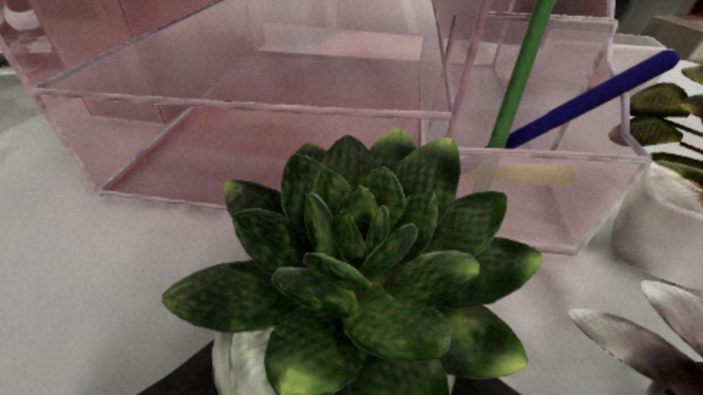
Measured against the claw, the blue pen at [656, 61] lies right.
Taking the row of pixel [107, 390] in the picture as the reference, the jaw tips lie above it.
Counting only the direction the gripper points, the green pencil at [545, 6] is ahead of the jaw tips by 12.7 cm.
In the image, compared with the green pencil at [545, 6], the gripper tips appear lower.
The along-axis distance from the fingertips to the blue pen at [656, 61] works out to 9.7 cm.
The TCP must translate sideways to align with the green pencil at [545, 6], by 11.0 cm right.
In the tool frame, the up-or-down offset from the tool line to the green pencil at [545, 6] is 10.7 cm up.
